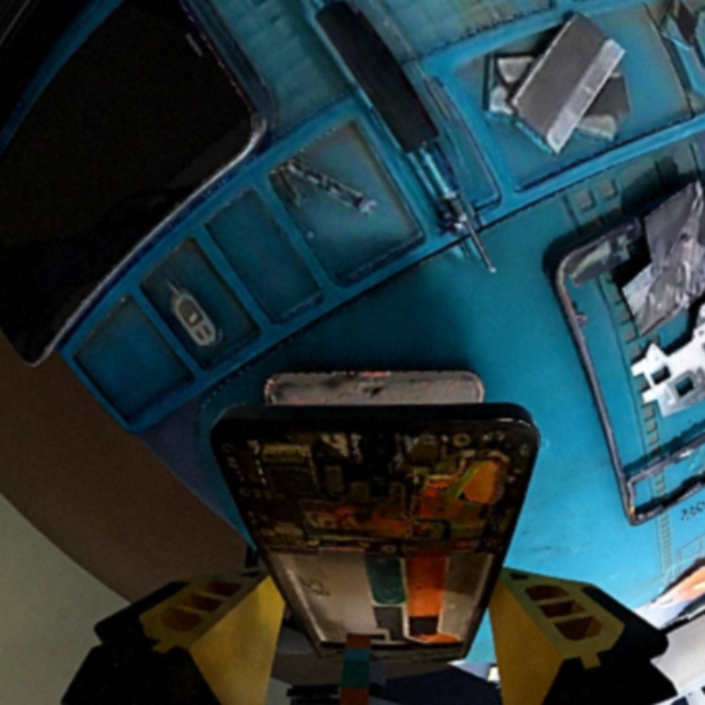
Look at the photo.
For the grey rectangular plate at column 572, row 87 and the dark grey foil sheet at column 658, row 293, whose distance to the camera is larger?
dark grey foil sheet
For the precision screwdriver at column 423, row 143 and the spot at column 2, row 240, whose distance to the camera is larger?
spot at column 2, row 240
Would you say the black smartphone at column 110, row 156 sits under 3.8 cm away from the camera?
no
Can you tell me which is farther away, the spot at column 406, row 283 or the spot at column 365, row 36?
spot at column 406, row 283
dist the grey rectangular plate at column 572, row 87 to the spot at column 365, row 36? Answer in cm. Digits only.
5.3
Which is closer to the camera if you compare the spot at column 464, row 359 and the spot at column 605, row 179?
spot at column 605, row 179
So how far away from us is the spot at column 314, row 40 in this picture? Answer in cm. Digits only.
8.0
